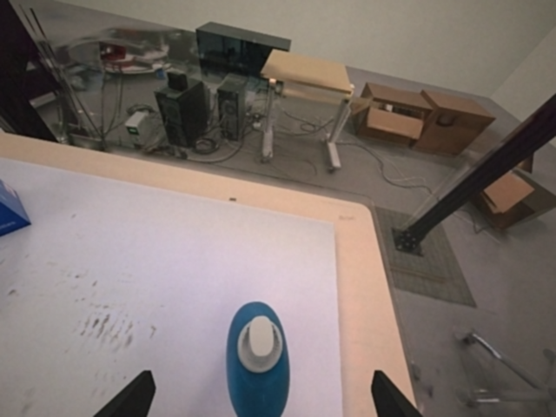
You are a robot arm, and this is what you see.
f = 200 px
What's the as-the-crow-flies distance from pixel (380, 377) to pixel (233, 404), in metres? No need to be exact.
0.13

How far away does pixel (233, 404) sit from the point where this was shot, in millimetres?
152

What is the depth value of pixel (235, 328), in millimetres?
171

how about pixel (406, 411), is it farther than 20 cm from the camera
No

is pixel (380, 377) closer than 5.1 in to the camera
Yes

